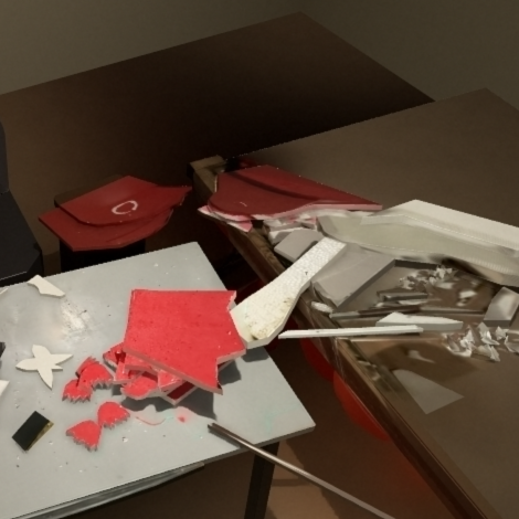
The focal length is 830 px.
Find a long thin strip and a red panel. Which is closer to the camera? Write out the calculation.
Long thin strip: pixel (274, 458), depth ~ 141.5 cm
Red panel: pixel (95, 237), depth ~ 202.2 cm
Compare the depths: 141.5 < 202.2
Closer to the camera: long thin strip
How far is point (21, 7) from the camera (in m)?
3.026
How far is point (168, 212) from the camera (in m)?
2.097
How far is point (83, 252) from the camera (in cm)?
210.3
